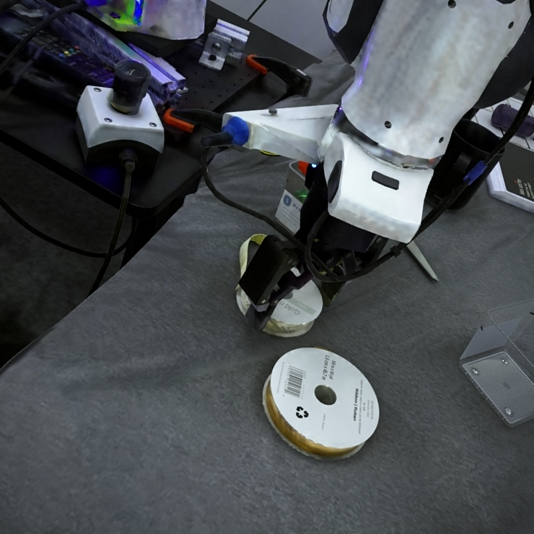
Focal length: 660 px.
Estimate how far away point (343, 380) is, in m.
0.58
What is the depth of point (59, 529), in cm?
42.3
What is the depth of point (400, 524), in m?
0.52
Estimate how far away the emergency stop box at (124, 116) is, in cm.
74.9
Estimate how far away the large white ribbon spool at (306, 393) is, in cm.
54.3
